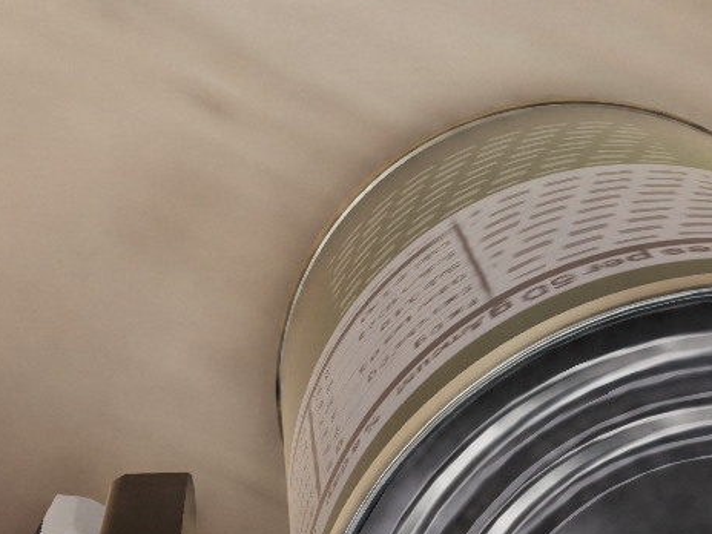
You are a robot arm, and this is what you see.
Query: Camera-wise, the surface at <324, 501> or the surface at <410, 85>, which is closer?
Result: The surface at <324, 501> is the nearer one.
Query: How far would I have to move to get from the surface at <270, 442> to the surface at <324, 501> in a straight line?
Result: It's about 2.6 inches.
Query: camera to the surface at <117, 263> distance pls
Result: Its depth is about 7.9 inches.
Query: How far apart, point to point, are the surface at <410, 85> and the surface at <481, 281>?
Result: 2.2 inches
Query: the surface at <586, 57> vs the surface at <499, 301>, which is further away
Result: The surface at <586, 57> is the farther one.
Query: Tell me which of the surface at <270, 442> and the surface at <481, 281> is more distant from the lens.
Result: The surface at <270, 442> is further.
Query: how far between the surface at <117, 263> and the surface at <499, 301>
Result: Just about 2.9 inches.
